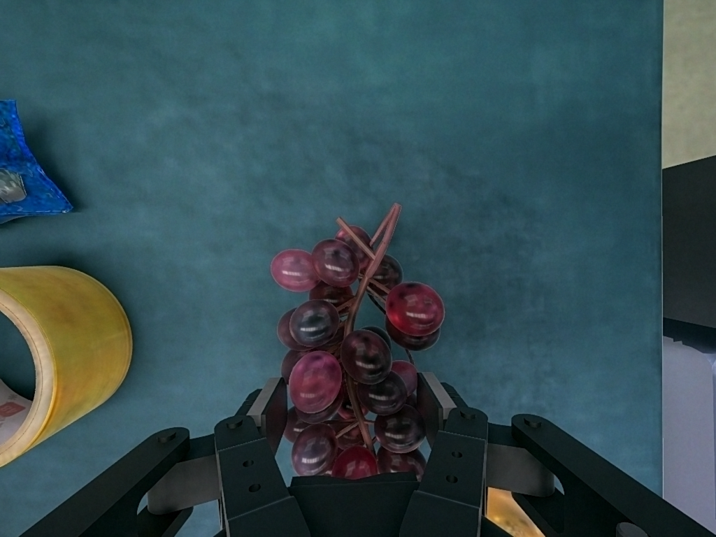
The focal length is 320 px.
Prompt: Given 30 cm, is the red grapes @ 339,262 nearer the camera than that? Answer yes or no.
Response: Yes

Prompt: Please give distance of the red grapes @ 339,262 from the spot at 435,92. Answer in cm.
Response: approx 13.4 cm

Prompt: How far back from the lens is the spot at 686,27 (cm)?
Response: 94.5 cm, roughly.

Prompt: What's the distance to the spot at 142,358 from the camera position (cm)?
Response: The camera is 19.3 cm from the spot at 142,358.

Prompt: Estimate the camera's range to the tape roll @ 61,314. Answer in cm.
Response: It's roughly 15.1 cm from the lens.

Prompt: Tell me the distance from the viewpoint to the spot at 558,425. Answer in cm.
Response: The spot at 558,425 sits about 20.5 cm away.

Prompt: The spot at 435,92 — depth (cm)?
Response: Looks like 19.1 cm.

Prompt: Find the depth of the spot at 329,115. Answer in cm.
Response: Estimated at 18.9 cm.

